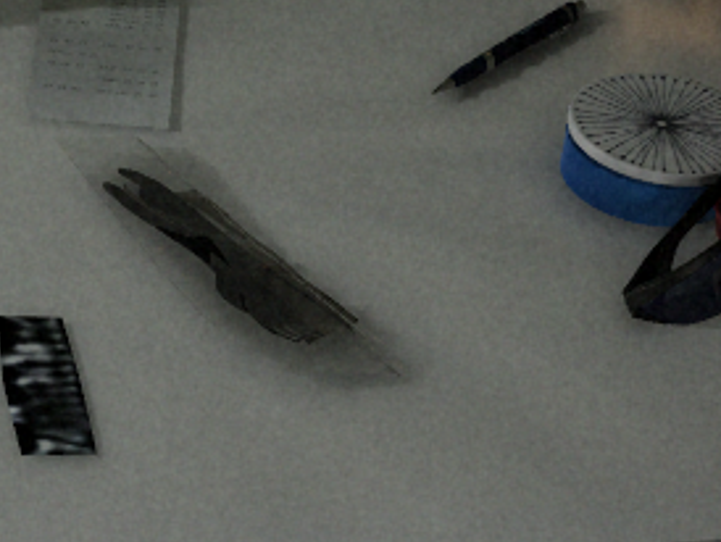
Say the depth of the spot at pixel (x=469, y=214). (in meters) Answer: 1.66
Estimate how far the long white receipt at (x=98, y=69) lies from the spot at pixel (x=501, y=253) in the physical scene. (in meters) Answer: 0.26
Is the spot at pixel (x=590, y=406) more distant from the camera than 1.1 m? Answer yes or no. Answer: yes
How far does the camera sit from the long white receipt at (x=98, y=69)? (in meters) Answer: 1.73
The spot at pixel (x=501, y=253) closer than 3 m to the lens? Answer yes or no. Answer: yes
the camera and the spot at pixel (x=119, y=56) less than 1 m apart? Answer yes or no. Answer: no
Compute the depth of the spot at pixel (x=243, y=190) in camera coordinates. (in meters) Answer: 1.65
Distance of the spot at pixel (x=630, y=256) from camera < 0.68 m? Answer yes or no. Answer: no
